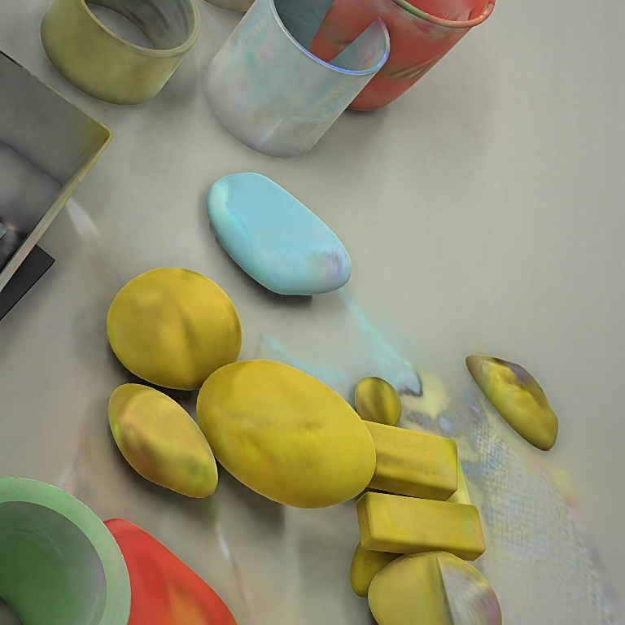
Is it the case that point (310, 608) is closer to the camera than point (334, 141)? Answer yes or no.
Yes.
Which one is less deep in the scene, point (348, 40) or point (185, 456)?
Point (185, 456).
Could you estimate how far the pale hollow cylinder at (263, 115) is from the camera? Answer in millimeters.
Around 1056 millimeters.
How far off is point (217, 229) from whoever took this picture? Answer in millimeters.
Around 1008 millimeters.
What distance separates point (155, 41) from the camera? Answer in millimeters.
Around 1080 millimeters.
Please verify whether the lens is less than 2600 millimeters from point (329, 4). Answer yes or no.
Yes.
Estimate the distance that separates point (185, 456) and the pale hollow cylinder at (263, 115). Answer in millimeters.
Around 293 millimeters.
